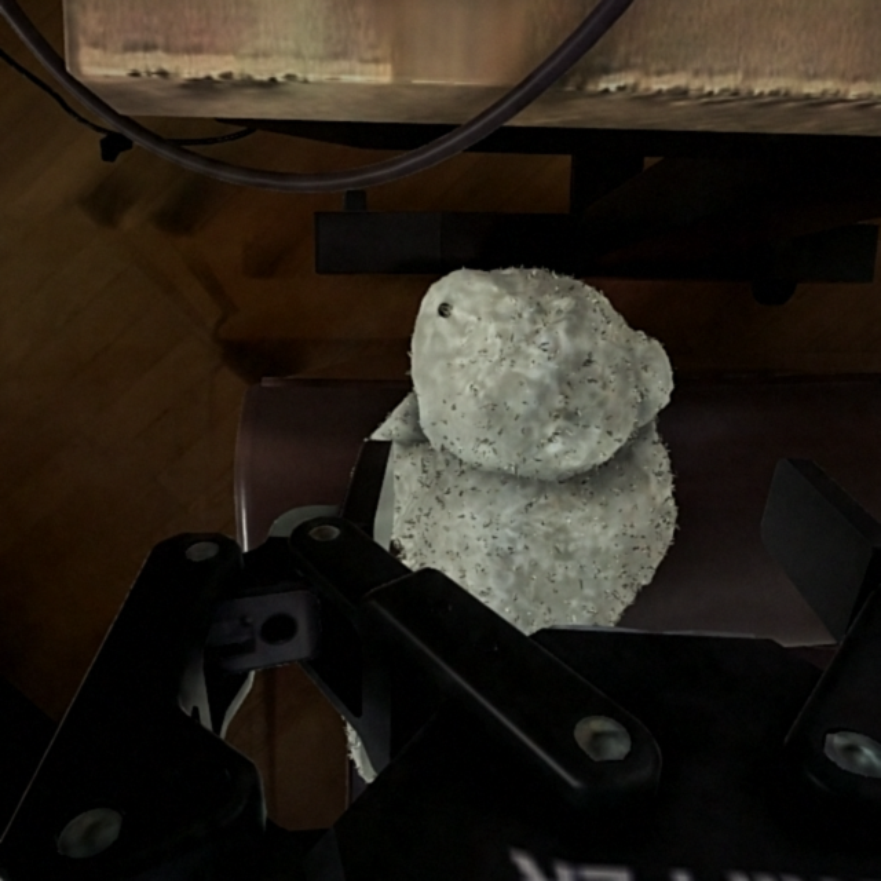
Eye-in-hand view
side-to-side offset of point x=640, y=76 from fingertips
Looks like 1.3 cm right.
Is point x=288, y=25 further left than the gripper is?
yep
Along the tool's pointing axis, how far past the tip is point x=398, y=95?
Around 3.0 cm to go.
State the lateral offset of point x=398, y=95 with respect to the gripper tips.
It comes to 4.3 cm left.
Up or down in the image to point at point x=640, y=76?
Go up.
